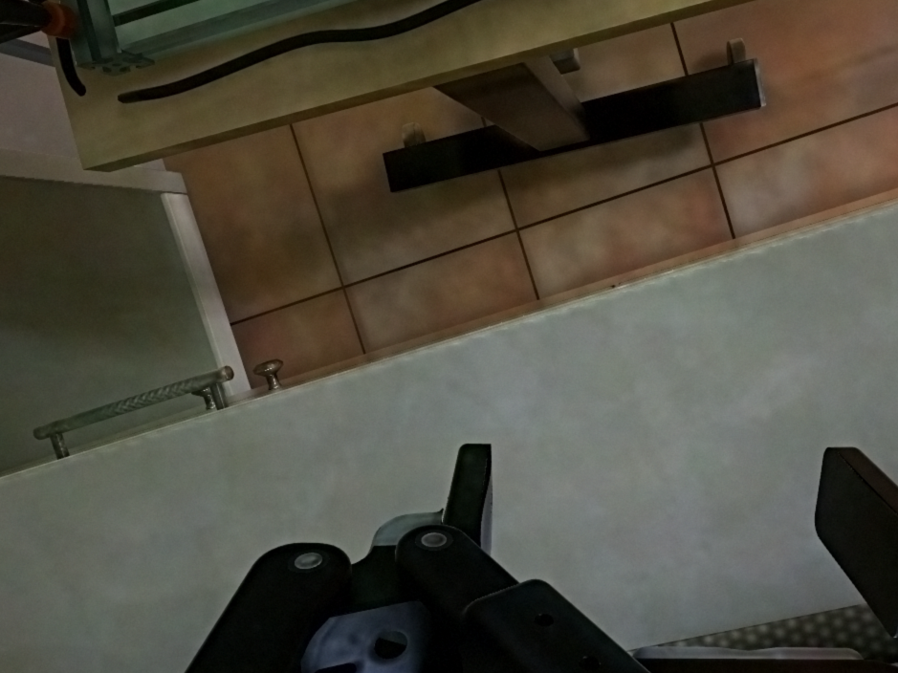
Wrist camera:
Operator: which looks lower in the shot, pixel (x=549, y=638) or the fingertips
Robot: pixel (x=549, y=638)
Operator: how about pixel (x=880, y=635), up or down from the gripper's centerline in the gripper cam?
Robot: down
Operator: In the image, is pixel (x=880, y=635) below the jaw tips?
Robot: yes
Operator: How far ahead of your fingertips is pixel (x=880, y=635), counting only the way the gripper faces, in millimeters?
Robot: 158
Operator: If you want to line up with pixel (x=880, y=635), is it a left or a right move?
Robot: right
